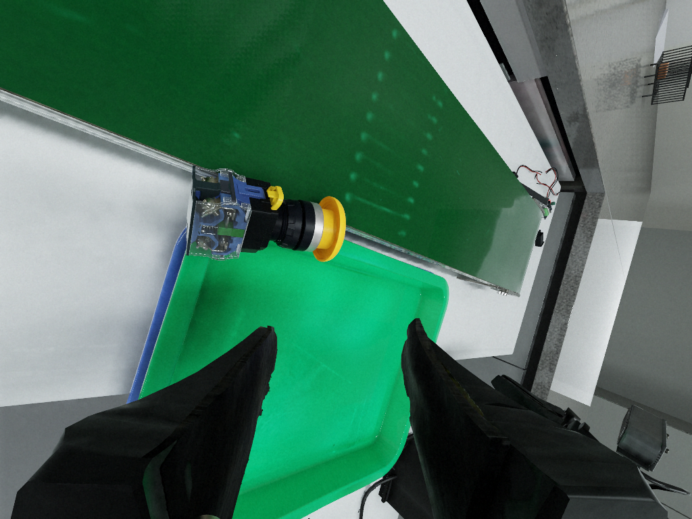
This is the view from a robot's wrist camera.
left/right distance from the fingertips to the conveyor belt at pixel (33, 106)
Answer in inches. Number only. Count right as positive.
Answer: -4.3
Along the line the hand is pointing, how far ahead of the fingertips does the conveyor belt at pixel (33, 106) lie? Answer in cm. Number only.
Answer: 1.8
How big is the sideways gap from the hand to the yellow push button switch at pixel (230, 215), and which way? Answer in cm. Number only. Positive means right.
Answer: -5.1
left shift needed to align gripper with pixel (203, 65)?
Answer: Yep.
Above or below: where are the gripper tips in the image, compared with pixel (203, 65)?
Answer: Below.
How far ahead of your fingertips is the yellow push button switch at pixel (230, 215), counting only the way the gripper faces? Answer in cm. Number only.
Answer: 3.1
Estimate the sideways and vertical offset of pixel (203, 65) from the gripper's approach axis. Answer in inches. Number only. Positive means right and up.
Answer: [-2.5, 4.3]
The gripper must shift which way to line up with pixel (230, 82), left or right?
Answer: left
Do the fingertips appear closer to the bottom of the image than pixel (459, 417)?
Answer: Nope.
